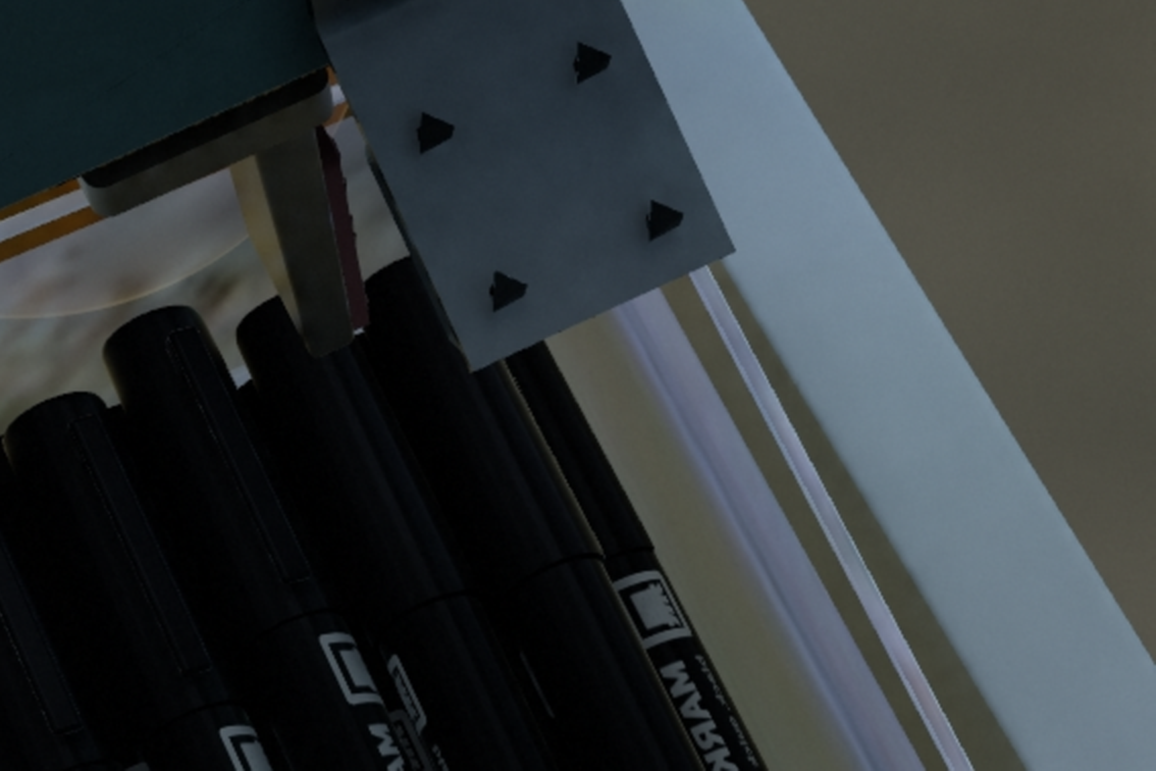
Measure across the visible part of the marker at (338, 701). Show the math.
Actual size ≈ 1.3 cm
Opposite edges: (275, 732), (375, 685)
Apparent size = √((375 − 275)² + (732 − 685)²) = 110 px
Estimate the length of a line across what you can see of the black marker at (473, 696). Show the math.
Actual size ≈ 1.4 cm
Opposite edges: (413, 724), (515, 677)
Apparent size = √((515 − 413)² + (724 − 677)²) = 112 px
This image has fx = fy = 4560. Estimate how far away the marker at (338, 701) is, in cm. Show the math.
Distance = focal length × actual size ÷ apparent size = 4560 × 1.3 ÷ 110 = 53.9 cm
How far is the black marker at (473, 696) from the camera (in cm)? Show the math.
Distance = focal length × actual size ÷ apparent size = 4560 × 1.4 ÷ 112 = 57.0 cm
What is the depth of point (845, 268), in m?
0.550
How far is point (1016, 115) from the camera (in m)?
1.486
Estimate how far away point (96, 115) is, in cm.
42.0
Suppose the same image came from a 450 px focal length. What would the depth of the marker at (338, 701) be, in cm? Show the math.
Distance = focal length × actual size ÷ apparent size = 450 × 1.3 ÷ 110 = 5.3 cm
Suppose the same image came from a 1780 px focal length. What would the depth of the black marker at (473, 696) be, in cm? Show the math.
Distance = focal length × actual size ÷ apparent size = 1780 × 1.4 ÷ 112 = 22.2 cm
